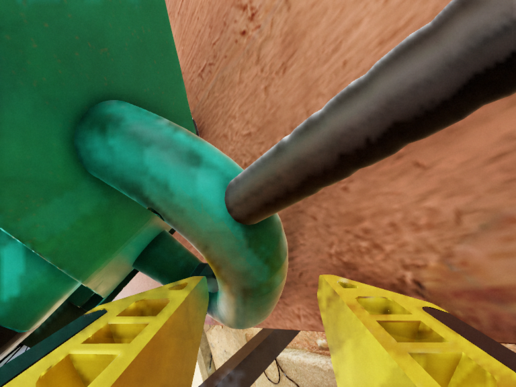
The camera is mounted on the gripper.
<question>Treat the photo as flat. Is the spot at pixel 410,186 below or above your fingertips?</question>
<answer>above</answer>
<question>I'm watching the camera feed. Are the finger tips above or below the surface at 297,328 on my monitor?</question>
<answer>above</answer>
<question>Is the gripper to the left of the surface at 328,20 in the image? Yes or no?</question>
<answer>yes</answer>
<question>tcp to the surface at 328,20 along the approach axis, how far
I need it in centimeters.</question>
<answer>3.0</answer>
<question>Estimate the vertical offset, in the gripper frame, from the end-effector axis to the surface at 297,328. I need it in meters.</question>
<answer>down by 0.046</answer>
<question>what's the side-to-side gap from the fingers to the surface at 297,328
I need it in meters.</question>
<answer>right by 0.020</answer>
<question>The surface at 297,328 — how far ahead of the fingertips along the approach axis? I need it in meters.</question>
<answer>0.016</answer>
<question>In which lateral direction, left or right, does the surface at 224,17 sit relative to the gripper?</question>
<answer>left</answer>
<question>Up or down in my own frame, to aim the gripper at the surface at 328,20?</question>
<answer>up</answer>
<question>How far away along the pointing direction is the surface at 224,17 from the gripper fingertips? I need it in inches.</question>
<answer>3.0</answer>
